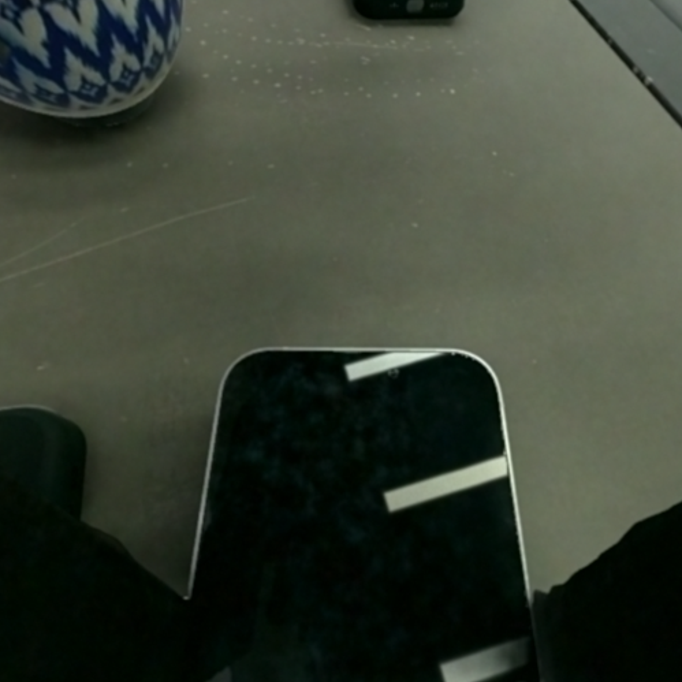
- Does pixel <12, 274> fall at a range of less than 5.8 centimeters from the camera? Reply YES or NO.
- NO
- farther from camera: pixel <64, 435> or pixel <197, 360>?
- Probably pixel <197, 360>.
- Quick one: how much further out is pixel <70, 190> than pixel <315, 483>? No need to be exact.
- Around 10 centimeters, I think.
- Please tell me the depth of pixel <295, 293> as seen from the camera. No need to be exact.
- Around 14 centimeters.
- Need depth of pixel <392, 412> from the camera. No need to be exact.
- The depth is 7 centimeters.
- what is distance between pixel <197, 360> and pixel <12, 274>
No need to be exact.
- Roughly 8 centimeters in a straight line.
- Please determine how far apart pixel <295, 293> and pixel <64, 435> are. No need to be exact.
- It's about 9 centimeters.
